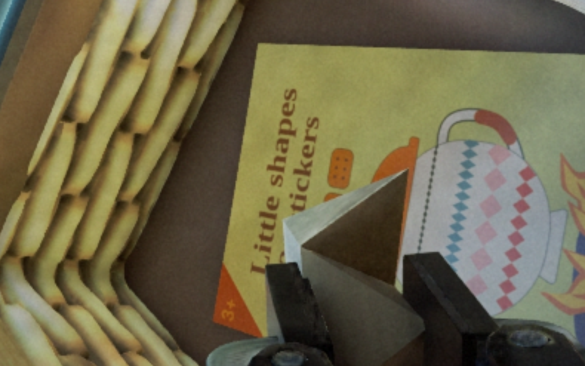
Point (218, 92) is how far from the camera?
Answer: 34.6 cm, roughly.
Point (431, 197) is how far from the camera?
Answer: 27.8 cm, roughly.
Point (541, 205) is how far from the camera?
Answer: 25.5 cm, roughly.
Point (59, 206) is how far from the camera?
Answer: 33.2 cm, roughly.
